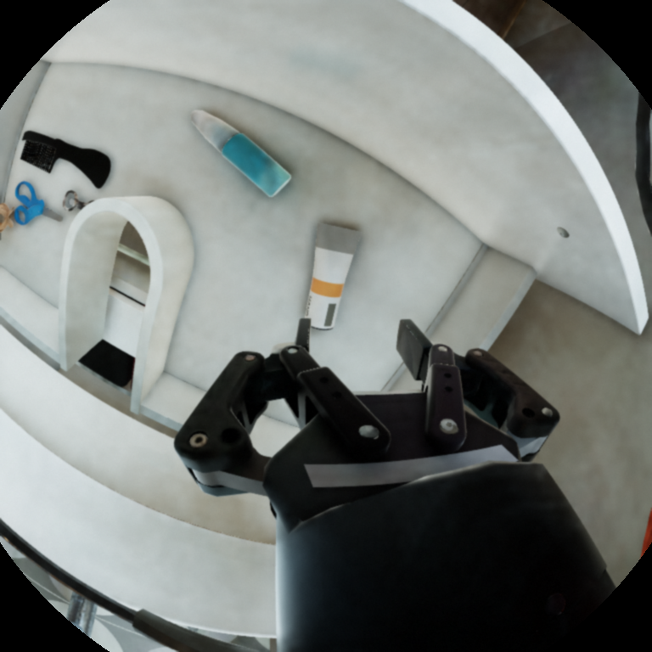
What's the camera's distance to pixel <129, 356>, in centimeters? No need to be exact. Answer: 45 centimeters.
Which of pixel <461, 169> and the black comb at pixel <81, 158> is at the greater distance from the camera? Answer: It's the black comb at pixel <81, 158>.
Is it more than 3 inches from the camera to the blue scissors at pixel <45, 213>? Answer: yes
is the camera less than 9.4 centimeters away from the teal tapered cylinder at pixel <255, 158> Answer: no
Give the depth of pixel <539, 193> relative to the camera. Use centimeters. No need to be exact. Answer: The camera is 10 centimeters from pixel <539, 193>.
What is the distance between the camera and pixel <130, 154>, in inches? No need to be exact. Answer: It's 7 inches away.
